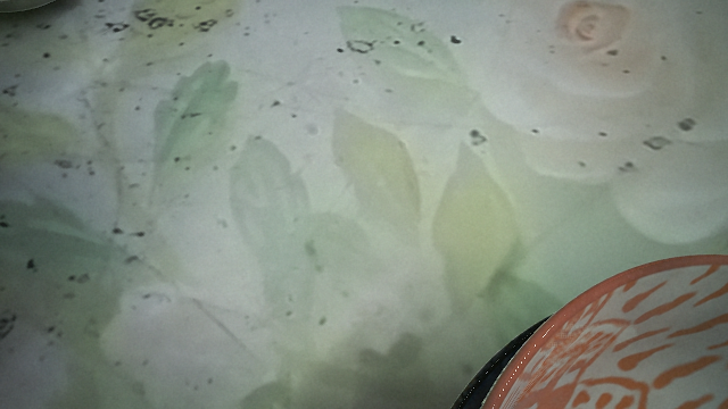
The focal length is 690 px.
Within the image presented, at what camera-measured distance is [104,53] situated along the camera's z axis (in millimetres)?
217

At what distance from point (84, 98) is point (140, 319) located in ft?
0.24

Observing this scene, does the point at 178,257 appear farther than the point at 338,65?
No

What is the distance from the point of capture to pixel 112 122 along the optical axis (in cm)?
20.5

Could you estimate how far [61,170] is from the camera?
0.641ft

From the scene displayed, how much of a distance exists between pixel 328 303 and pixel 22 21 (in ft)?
0.45

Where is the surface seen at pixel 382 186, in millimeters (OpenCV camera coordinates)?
(6, -5, 205)

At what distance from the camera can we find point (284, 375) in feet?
0.57

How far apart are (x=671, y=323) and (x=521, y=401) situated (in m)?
0.03

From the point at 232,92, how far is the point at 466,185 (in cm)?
7.9

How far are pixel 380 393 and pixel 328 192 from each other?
0.198ft

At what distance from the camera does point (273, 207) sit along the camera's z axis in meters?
0.20

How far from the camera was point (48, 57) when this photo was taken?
0.702 ft

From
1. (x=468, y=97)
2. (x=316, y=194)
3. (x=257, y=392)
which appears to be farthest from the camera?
(x=468, y=97)

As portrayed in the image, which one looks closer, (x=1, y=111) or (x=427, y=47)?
(x=1, y=111)

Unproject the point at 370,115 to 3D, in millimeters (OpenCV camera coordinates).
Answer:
(2, -28, 217)

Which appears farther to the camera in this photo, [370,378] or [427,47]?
[427,47]

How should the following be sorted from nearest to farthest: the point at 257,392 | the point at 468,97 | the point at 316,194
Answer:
the point at 257,392 < the point at 316,194 < the point at 468,97

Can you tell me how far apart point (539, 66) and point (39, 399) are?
0.598ft

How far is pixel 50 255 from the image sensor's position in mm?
183

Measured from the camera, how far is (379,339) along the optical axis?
0.598 ft

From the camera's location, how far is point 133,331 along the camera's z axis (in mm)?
176

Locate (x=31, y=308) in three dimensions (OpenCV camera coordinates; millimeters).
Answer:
(-85, 27, 176)
